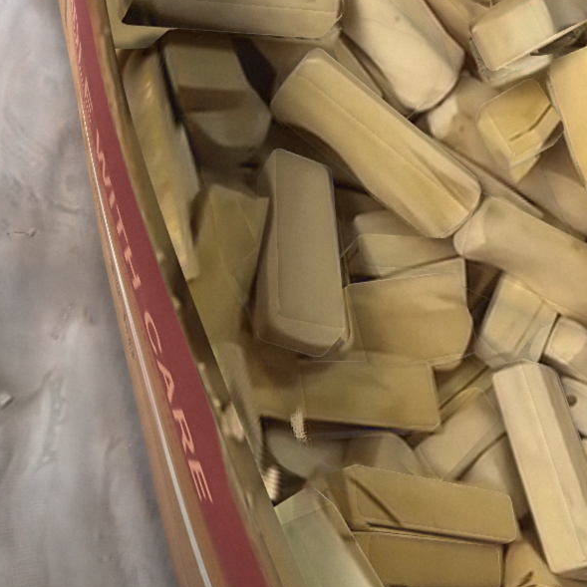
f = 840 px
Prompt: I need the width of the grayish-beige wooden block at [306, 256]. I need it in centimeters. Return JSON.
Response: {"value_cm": 3.6}

